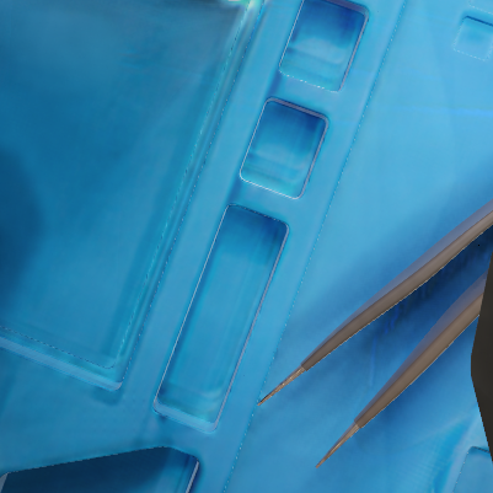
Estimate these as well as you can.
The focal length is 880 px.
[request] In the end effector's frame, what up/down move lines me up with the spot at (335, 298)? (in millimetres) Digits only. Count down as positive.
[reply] 44
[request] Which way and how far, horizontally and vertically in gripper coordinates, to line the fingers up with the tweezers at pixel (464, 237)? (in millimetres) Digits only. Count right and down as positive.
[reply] [49, 28]
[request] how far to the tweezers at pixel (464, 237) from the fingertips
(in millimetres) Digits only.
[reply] 78
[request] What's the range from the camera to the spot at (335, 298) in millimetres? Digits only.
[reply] 150
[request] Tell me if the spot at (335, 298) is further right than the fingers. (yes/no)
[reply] yes
